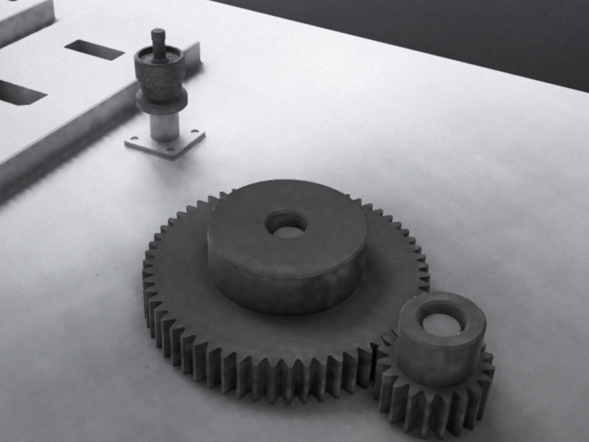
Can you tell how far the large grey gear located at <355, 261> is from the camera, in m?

about 0.175 m

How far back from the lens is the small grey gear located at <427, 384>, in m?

about 0.159 m

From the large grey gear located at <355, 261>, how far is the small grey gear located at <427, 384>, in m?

about 0.030 m

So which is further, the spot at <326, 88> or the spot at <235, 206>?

the spot at <326, 88>

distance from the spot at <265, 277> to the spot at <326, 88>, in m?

about 0.125 m

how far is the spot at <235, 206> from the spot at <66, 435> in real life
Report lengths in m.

about 0.057 m

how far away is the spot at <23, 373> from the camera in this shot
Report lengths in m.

about 0.173 m

